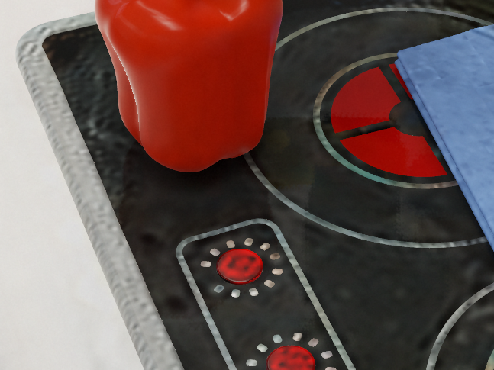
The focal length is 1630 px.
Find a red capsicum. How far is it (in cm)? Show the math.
Pixel: (198, 62)
Opposite edges: (113, 65), (280, 22)
Apparent size = sqrt((280 - 113)**2 + (65 - 22)**2) = 172 px
Actual size ~ 4.8 cm
Distance = focal length * actual size / apparent size = 1630 * 4.8 / 172 = 45.5 cm
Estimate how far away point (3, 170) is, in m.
0.464
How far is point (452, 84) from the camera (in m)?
0.491
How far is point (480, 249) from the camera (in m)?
0.445
